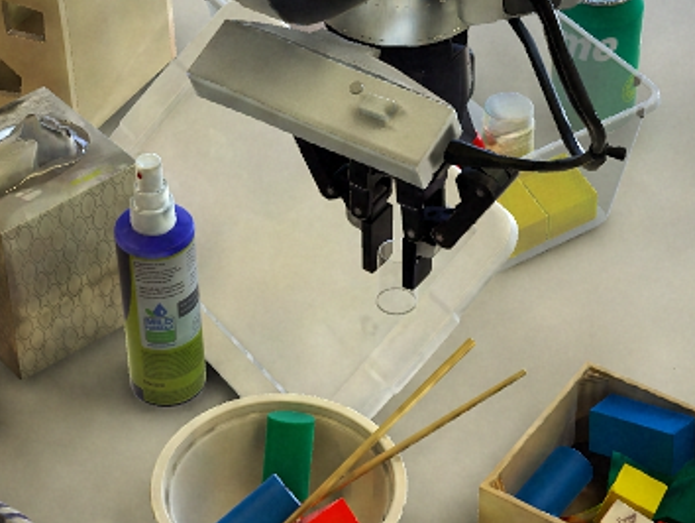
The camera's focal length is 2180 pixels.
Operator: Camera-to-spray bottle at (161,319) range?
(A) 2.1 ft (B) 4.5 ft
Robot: (B)
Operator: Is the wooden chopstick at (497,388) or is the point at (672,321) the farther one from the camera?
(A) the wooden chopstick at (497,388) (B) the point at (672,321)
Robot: (B)
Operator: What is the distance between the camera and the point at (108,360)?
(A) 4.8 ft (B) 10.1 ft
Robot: (A)
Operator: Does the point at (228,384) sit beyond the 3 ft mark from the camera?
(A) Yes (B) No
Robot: (A)
